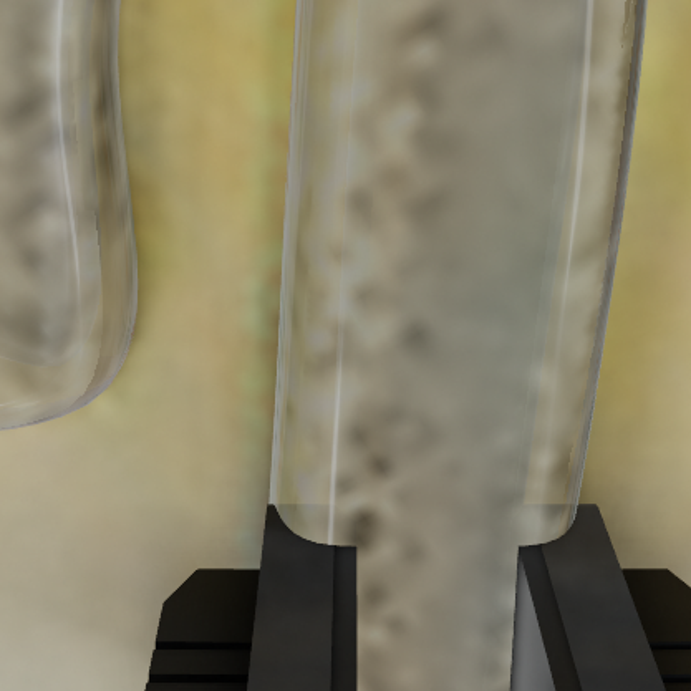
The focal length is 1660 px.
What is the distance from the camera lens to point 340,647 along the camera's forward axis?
103 millimetres

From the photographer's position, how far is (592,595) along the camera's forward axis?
10.9 cm

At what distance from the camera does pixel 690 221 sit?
0.396 feet

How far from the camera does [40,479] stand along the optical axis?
12.7 cm

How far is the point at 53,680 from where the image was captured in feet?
0.44
